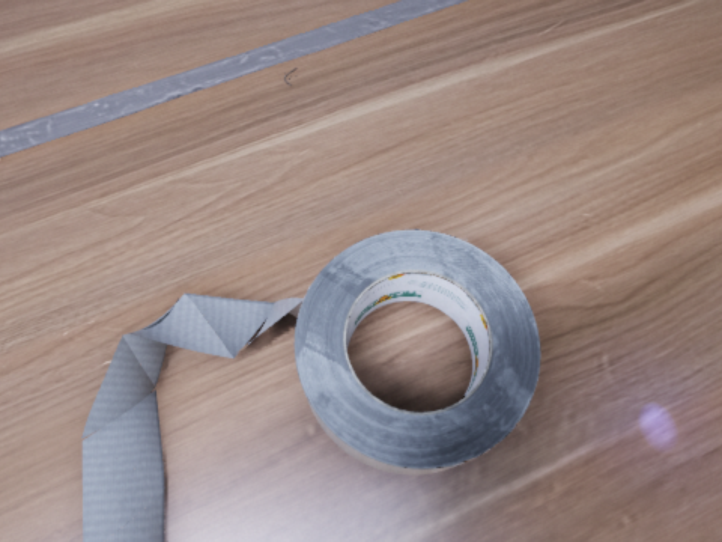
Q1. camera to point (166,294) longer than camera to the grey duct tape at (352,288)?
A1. Yes.

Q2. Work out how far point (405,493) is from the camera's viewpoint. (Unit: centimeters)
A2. 31.0

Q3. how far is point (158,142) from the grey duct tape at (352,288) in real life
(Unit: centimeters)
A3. 20.2

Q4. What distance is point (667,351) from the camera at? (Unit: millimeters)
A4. 345

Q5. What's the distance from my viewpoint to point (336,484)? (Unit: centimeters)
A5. 31.1

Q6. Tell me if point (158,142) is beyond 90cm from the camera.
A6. No.

